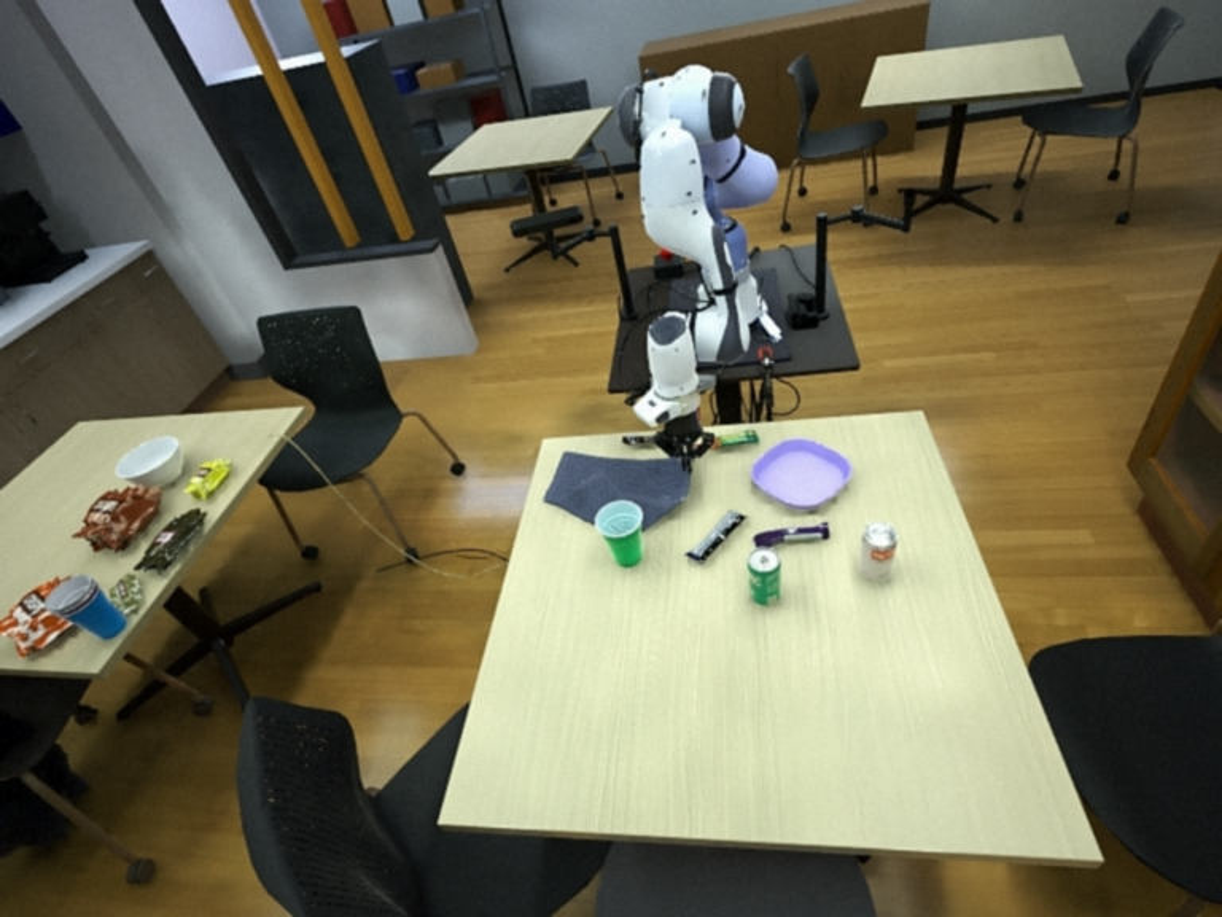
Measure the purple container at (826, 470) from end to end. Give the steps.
Actual span ≈ 18.6 cm
Edge pixels: (763, 455), (838, 492)
Span in the image = √((838 - 763)² + (492 - 455)²) = 84 px
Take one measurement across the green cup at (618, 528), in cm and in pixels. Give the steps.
Actual span ≈ 12.7 cm
Edge pixels: (618, 501), (618, 565)
Span in the image = 565 - 501 = 64 px
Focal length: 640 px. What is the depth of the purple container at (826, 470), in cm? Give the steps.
Depth = focal length × actual span / span in the image = 640 × 18.6 / 84 = 141.7 cm
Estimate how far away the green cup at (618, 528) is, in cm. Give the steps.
Depth = focal length × actual span / span in the image = 640 × 12.7 / 64 = 127.0 cm
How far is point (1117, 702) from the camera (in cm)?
119.8
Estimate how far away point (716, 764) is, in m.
0.976
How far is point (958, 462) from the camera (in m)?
2.256
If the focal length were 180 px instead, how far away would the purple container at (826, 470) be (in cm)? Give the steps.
Depth = focal length × actual span / span in the image = 180 × 18.6 / 84 = 39.9 cm
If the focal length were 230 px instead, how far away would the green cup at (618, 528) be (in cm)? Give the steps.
Depth = focal length × actual span / span in the image = 230 × 12.7 / 64 = 45.6 cm
